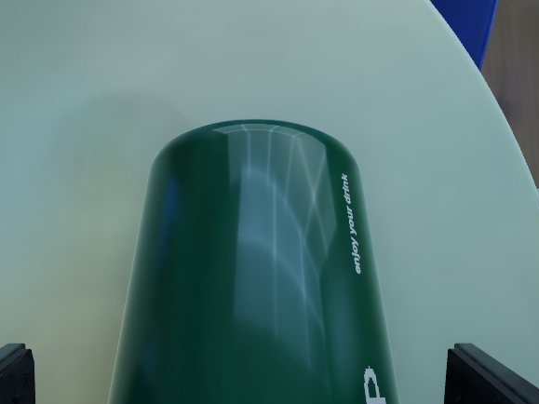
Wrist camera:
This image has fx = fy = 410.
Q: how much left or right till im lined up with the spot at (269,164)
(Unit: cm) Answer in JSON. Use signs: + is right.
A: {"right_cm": 0.7}
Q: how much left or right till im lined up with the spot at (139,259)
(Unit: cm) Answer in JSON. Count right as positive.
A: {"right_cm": -2.6}
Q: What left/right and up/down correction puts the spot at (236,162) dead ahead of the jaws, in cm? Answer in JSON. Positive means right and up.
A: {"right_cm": -0.1, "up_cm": 5.3}
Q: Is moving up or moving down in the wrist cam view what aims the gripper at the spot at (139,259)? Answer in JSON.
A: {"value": "up"}
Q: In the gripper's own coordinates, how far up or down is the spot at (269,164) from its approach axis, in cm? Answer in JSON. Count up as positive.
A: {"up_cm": 5.3}
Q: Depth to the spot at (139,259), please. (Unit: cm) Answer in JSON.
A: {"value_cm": 10.4}
